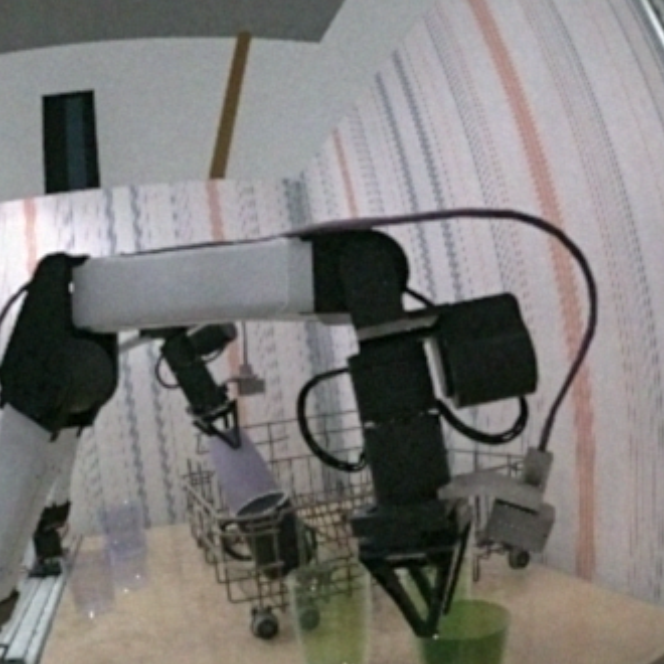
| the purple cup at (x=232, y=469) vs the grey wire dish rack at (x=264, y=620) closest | The grey wire dish rack. |
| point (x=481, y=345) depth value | 34.9 cm. |
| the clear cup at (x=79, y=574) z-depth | 63.4 cm. |
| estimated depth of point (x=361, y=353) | 35.8 cm. |
